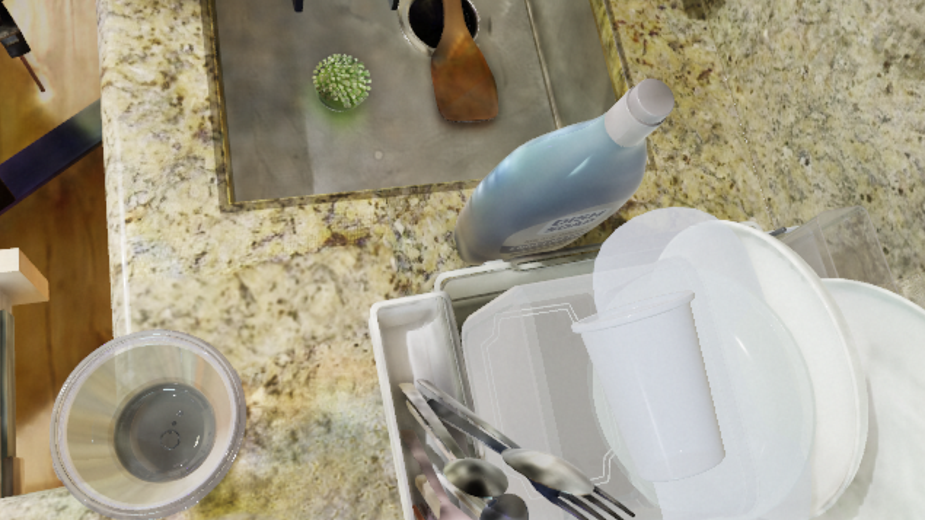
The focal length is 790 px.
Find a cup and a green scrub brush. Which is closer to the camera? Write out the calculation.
Cup: at (660, 343), depth ≈ 43.5 cm
Green scrub brush: at (344, 95), depth ≈ 84.3 cm
Depths: 43.5 < 84.3
Answer: cup
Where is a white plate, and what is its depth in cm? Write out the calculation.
Pixel: (815, 327)
Edges: (774, 237), (848, 484)
Apparent size = sqrt((848 - 774)^2 + (484 - 237)^2) = 258 px
True size ≈ 15.5 cm
Depth = focal length * true size / apparent size = 790 * 15.5 / 258 = 47.5 cm
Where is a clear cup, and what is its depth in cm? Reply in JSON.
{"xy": [136, 399], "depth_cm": 56.6}
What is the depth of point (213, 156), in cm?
65.6
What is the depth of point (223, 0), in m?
0.878
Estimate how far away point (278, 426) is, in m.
0.599
